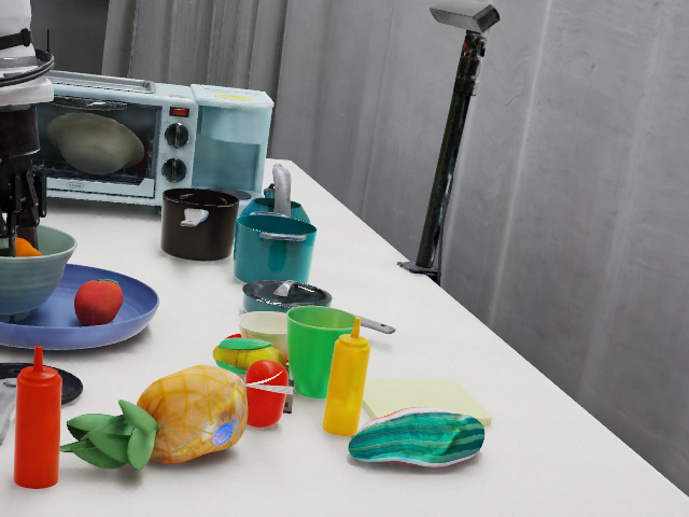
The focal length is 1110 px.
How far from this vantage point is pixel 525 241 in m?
1.829

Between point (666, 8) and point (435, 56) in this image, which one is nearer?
point (666, 8)

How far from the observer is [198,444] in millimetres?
936

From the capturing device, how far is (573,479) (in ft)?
3.375

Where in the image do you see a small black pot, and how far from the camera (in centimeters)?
(193, 234), 157.9 centimeters

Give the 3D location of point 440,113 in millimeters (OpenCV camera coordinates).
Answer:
(199, -300, 2289)

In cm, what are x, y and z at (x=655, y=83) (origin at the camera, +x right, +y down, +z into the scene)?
(43.0, -24.2, 153.1)

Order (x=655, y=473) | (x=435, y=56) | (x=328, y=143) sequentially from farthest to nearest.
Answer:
1. (x=328, y=143)
2. (x=435, y=56)
3. (x=655, y=473)

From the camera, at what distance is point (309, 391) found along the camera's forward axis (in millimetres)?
1138

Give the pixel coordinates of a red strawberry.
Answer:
[96,304]

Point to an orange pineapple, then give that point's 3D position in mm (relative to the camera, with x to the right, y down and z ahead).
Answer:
(215, 415), at (-109, 133, 938)

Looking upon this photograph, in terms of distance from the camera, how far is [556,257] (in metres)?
1.768

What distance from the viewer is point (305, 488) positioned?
94.0cm

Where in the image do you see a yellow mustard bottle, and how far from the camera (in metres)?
[351, 385], 1.042 metres

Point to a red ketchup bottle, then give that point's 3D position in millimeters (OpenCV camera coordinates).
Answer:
(39, 434), at (-239, 138, 864)

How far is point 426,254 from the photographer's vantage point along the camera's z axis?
5.585ft

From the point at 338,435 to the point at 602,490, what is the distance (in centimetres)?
24.9

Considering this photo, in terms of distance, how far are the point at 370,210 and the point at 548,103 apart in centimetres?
86.1

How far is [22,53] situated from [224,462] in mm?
498

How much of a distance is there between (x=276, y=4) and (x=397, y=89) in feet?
2.090

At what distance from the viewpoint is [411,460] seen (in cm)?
99.3

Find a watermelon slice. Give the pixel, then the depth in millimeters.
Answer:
(447, 432), 1000 millimeters

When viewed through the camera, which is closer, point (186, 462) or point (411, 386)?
point (186, 462)
